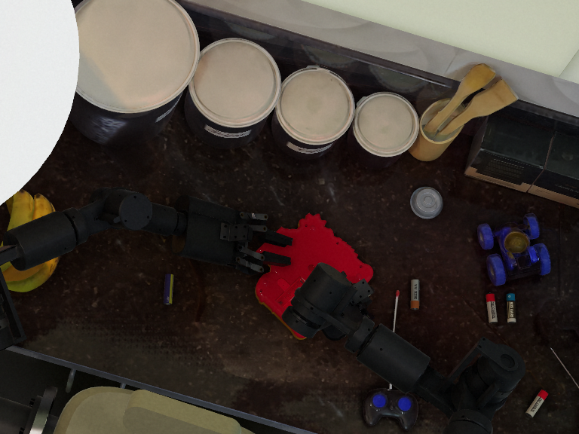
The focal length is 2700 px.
The scene depth at the medium black canister at pixel 247,91 is 14.3 ft.
In camera coordinates, the wooden spoon at pixel 471,79 has a depth of 14.1 ft.
The z-distance from the camera to point 67,413 is 12.1 ft.
